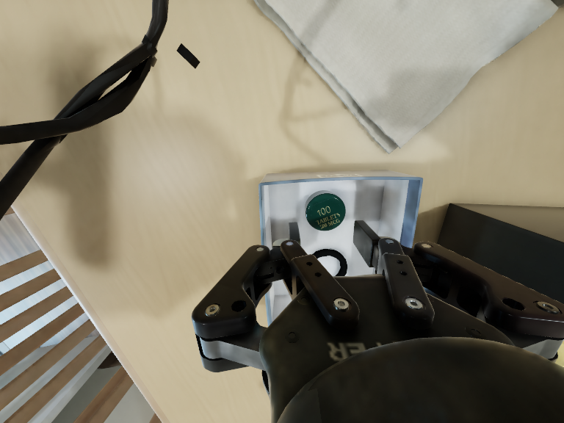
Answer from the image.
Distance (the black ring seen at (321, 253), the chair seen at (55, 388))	55.3 cm.
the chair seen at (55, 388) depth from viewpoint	35.9 cm.
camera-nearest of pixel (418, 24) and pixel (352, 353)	Pixel (352, 353).
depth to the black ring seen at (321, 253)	22.0 cm.
